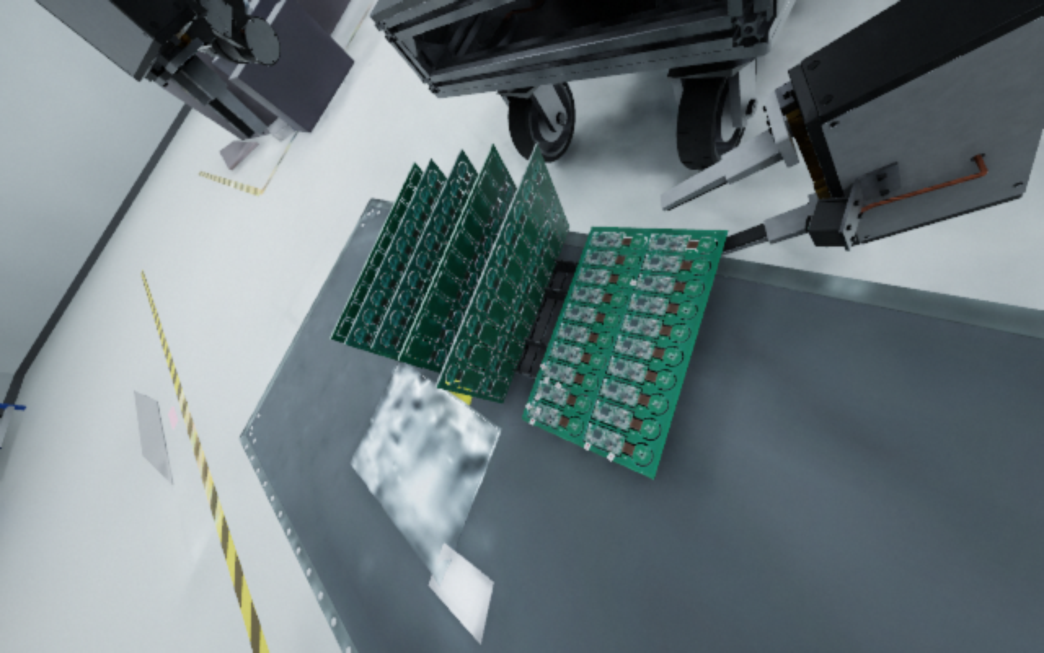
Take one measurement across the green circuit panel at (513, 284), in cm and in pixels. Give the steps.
Physical size ≈ 21.8 cm
Endpoints: (468, 395), (554, 188)
Size in pixels = √((554 - 468)² + (395 - 188)²) = 224 px
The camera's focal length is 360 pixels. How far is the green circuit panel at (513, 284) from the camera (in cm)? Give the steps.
Depth = focal length · physical size / size in pixels = 360 · 21.8 / 224 = 35.0 cm
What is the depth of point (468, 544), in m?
0.381
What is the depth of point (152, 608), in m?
1.012
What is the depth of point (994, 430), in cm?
22.1
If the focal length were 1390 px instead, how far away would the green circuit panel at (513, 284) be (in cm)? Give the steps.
Depth = focal length · physical size / size in pixels = 1390 · 21.8 / 224 = 135.3 cm
